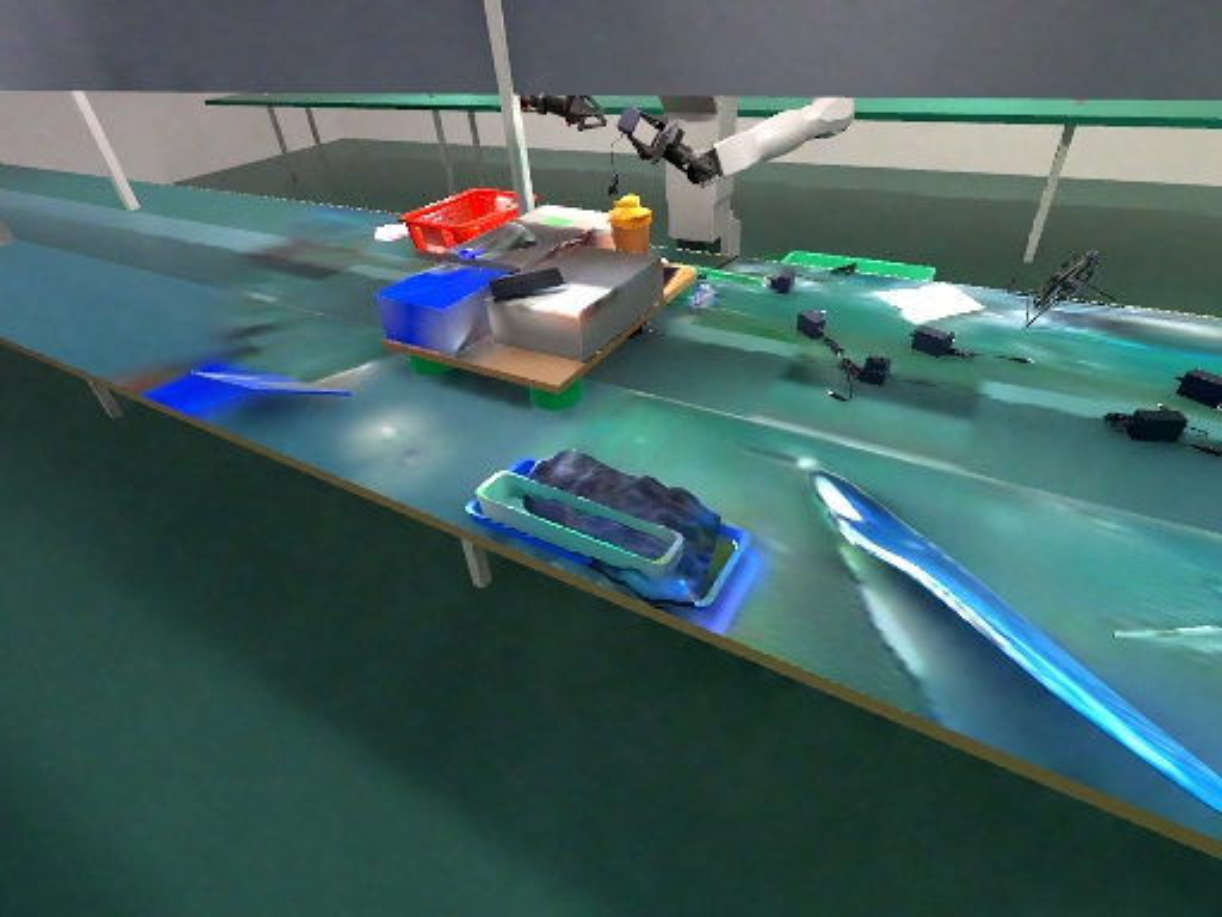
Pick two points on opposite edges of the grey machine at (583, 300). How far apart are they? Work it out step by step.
Real size ≈ 36.0 cm
Endpoints: (509, 346), (660, 255)
Size in pixels = √((660 - 509)² + (346 - 255)²) = 176 px
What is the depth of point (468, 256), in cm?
133.1
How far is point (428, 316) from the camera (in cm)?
120.5
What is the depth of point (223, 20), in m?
1.799
